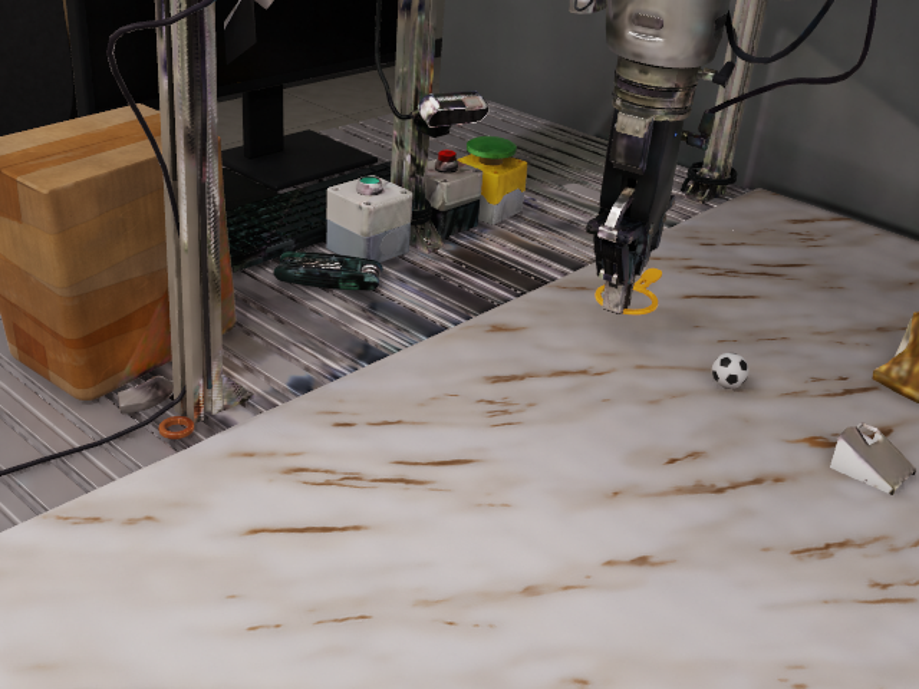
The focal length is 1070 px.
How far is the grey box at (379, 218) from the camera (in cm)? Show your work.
Real size ≈ 9.3 cm
Endpoints: (327, 217), (410, 219)
Apparent size = √((410 − 327)² + (219 − 217)²) = 83 px
Depth = focal length × real size ÷ apparent size = 1070 × 9.3 ÷ 83 = 119.9 cm
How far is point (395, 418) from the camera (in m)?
0.94
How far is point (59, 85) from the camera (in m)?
1.90
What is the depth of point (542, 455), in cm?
90.5
